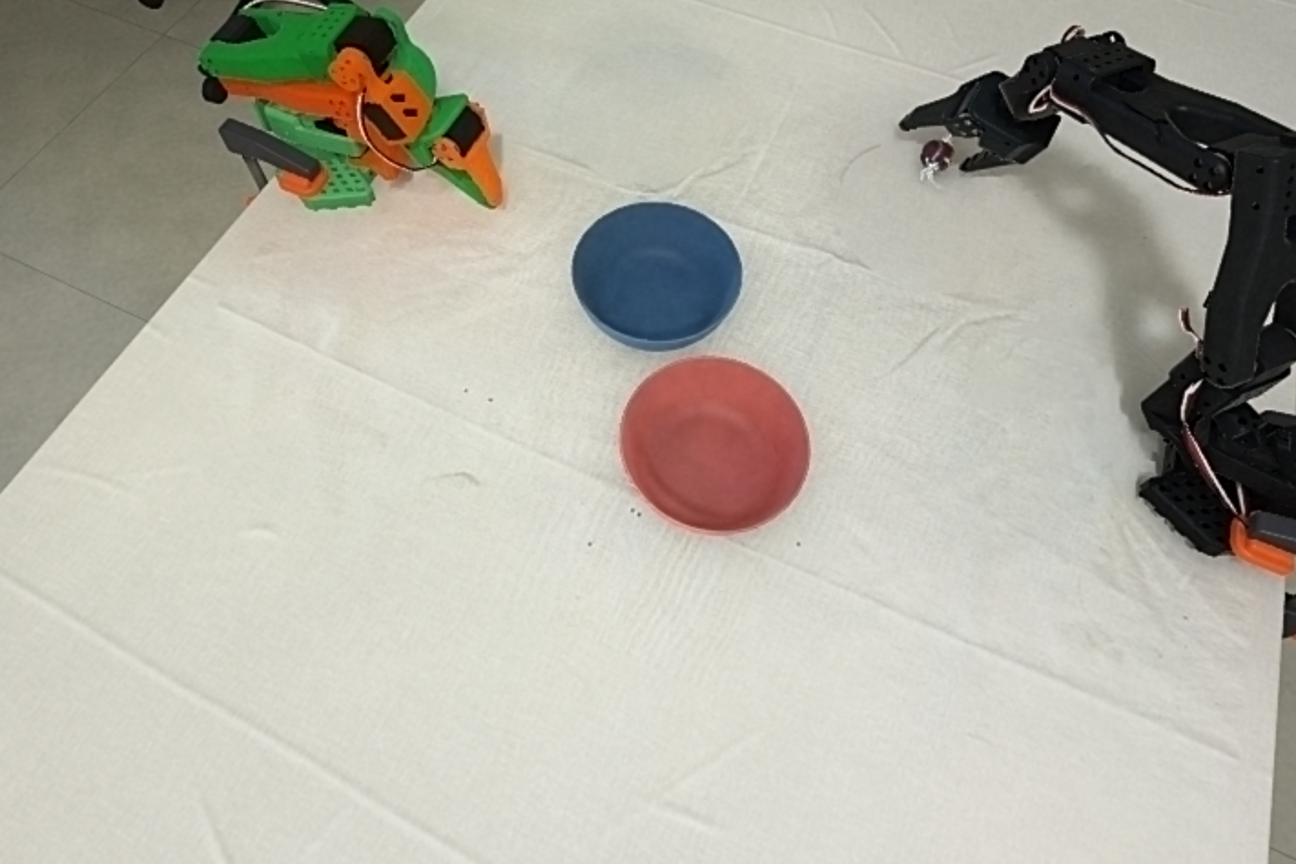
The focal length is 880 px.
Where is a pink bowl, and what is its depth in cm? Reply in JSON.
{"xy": [688, 462], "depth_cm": 62.0}
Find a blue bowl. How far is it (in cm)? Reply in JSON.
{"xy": [686, 277], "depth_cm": 70.2}
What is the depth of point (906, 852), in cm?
49.9
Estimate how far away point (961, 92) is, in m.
0.69
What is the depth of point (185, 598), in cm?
57.6
